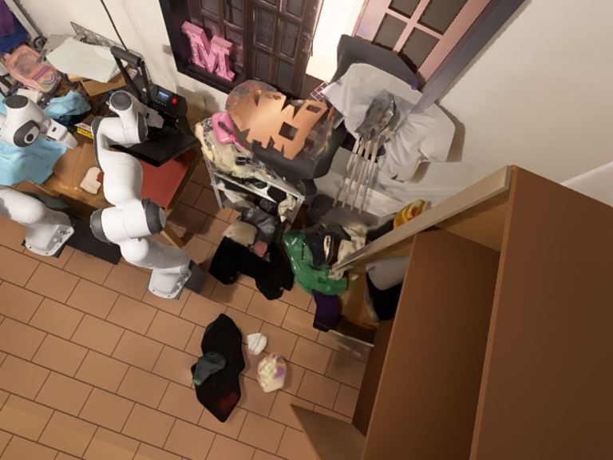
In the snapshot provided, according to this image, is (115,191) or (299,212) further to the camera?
(299,212)

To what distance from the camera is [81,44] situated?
1664 millimetres

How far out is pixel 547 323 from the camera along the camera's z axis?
0.759 metres

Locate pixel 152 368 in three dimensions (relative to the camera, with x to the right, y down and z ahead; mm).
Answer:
(-1040, 933, 2211)

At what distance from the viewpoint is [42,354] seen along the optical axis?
83.29 inches

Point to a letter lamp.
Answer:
(201, 46)

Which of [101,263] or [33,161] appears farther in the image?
[101,263]

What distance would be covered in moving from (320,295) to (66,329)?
68.12 inches

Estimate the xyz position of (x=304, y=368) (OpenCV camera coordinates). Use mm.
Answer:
(-15, 1009, 2391)

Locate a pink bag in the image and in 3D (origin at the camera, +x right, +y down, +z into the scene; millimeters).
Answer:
(47, 78), at (-1379, -805, 1747)

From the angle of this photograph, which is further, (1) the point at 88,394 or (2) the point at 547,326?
(1) the point at 88,394

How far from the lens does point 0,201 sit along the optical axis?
125.9 cm

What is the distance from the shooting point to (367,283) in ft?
7.433

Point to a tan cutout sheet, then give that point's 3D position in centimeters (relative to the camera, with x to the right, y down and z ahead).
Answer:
(247,111), at (-27.6, -55.8, 154.6)

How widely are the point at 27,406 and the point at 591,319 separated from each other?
2856mm

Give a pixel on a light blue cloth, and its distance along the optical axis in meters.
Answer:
(72, 99), 1.695 meters

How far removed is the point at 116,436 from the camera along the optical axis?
2080 millimetres

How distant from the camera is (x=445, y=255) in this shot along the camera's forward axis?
51.79 inches

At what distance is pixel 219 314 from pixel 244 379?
0.486 meters

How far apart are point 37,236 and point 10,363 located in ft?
3.830

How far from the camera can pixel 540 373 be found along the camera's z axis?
72.5cm
